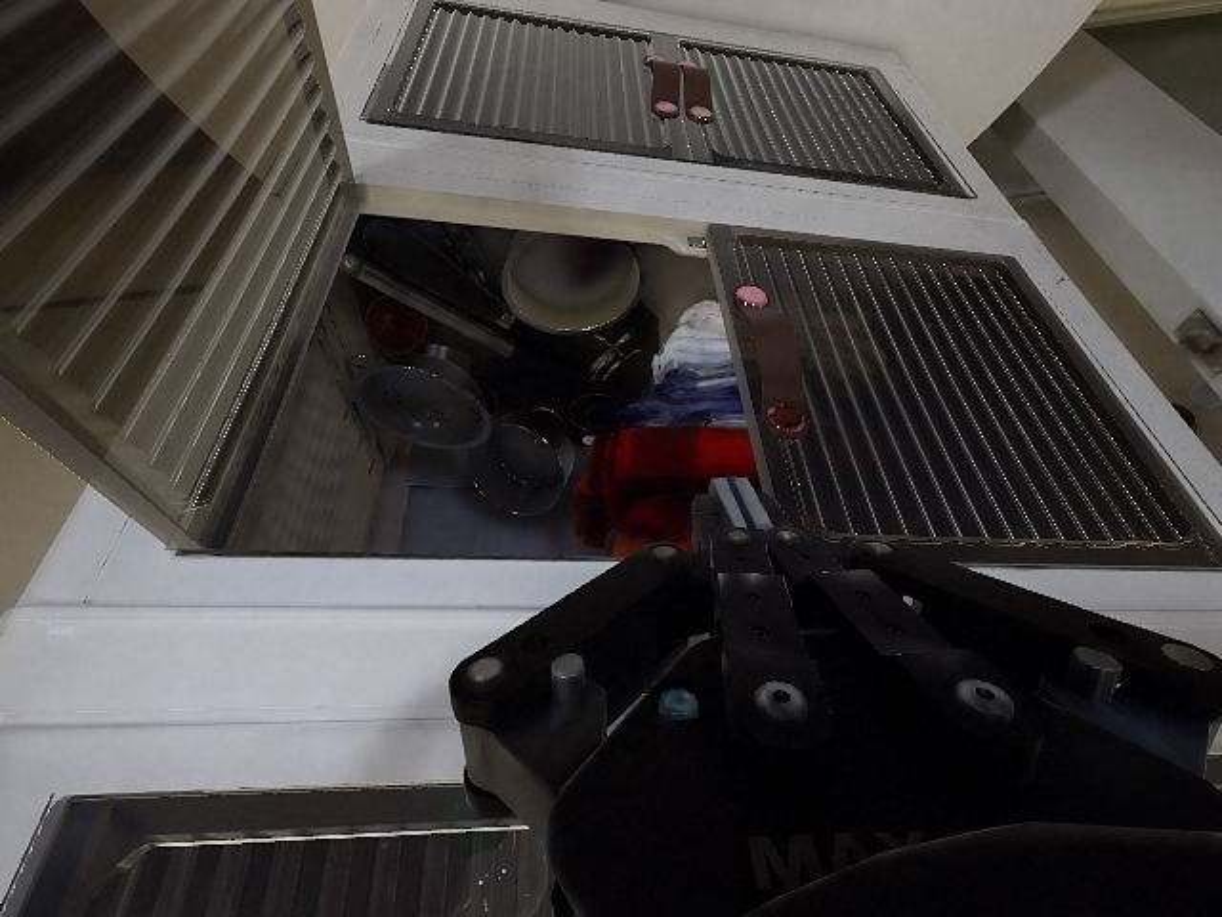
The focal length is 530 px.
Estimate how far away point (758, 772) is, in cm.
6.4
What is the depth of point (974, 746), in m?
0.06
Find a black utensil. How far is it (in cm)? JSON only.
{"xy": [468, 291], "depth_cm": 33.7}
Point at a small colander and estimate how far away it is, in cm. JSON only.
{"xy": [428, 392], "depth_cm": 42.1}
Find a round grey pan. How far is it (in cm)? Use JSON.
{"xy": [518, 484], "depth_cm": 48.0}
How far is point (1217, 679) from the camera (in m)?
0.08
